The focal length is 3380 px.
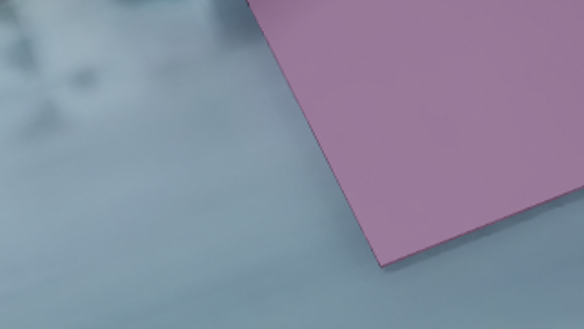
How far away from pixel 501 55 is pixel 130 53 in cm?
5.9

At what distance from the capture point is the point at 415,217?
52.3 cm

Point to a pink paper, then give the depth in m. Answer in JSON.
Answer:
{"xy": [412, 48], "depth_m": 0.537}

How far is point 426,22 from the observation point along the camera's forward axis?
1.768 ft

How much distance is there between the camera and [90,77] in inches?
21.15

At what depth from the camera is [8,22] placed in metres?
0.541

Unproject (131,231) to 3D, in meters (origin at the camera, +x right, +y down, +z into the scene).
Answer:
(-0.025, 0.010, 0.524)

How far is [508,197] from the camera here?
525 mm

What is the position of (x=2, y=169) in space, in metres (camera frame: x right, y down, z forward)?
(-0.045, 0.001, 0.530)

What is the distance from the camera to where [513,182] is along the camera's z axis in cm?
52.6

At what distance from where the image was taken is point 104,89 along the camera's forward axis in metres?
0.536

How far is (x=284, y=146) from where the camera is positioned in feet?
1.744
